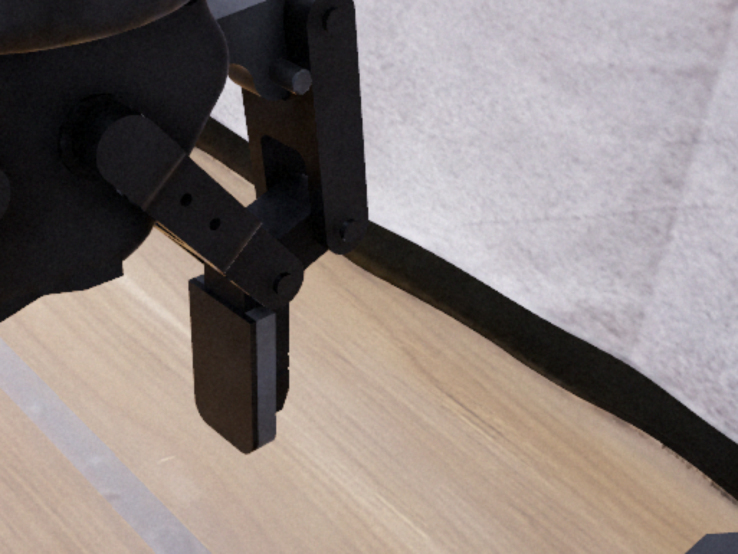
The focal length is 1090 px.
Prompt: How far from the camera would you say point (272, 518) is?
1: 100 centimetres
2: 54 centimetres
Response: 2: 54 centimetres

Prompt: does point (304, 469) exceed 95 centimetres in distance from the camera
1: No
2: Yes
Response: 1: No

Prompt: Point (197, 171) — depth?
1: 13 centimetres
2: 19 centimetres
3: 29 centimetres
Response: 2: 19 centimetres

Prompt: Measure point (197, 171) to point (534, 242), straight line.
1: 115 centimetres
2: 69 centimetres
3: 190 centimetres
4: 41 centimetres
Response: 4: 41 centimetres

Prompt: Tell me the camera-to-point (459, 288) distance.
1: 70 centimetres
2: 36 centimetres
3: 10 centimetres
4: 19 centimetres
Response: 1: 70 centimetres

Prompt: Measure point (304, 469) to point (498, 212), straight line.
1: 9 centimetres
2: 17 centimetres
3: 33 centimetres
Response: 2: 17 centimetres

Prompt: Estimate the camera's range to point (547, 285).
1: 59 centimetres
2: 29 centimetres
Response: 1: 59 centimetres

